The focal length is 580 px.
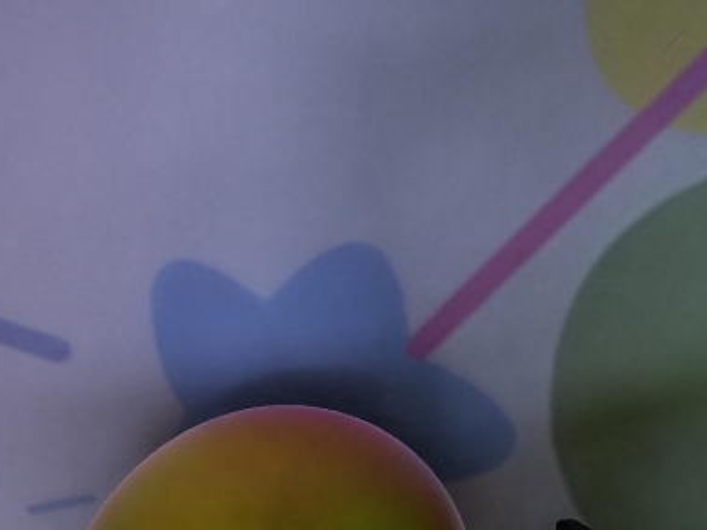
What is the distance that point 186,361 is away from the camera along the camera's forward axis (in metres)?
0.119

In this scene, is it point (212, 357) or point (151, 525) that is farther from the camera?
point (212, 357)

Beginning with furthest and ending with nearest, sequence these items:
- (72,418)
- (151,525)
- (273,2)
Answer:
(72,418), (273,2), (151,525)

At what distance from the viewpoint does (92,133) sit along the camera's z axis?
106mm

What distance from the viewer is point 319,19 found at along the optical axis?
0.331 ft

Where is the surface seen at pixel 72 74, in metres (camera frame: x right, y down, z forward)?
(-0.051, -0.035, 0.103)

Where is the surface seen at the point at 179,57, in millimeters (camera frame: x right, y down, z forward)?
(-31, -37, 102)

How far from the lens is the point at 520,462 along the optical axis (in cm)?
12.7

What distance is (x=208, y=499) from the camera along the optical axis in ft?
0.256

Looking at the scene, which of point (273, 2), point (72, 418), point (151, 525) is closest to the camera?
point (151, 525)

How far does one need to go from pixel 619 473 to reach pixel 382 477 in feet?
0.225

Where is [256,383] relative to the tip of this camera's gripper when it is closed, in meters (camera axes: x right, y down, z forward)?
(-0.012, -0.025, 0.022)

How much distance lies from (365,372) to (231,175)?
1.90 inches

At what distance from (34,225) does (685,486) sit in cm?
14.7

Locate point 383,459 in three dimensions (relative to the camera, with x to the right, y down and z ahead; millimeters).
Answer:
(5, 30, 91)

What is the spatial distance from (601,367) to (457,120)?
0.192 ft

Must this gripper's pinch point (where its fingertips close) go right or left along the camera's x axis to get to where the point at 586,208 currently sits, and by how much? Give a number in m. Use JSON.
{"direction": "right", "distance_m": 0.052}

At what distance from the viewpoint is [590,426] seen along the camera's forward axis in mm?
124

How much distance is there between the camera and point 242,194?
0.359 ft

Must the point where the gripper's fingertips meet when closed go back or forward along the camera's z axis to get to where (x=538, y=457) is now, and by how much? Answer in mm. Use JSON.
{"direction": "forward", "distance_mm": 28}

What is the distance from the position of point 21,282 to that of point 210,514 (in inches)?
2.66

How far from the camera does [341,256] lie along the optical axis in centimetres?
11.3

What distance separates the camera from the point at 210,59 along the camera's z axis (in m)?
0.102

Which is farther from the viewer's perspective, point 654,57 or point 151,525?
point 654,57

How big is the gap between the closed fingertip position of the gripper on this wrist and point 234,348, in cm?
4.2

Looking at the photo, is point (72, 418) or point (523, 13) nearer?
point (523, 13)

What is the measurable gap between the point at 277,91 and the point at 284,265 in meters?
0.033
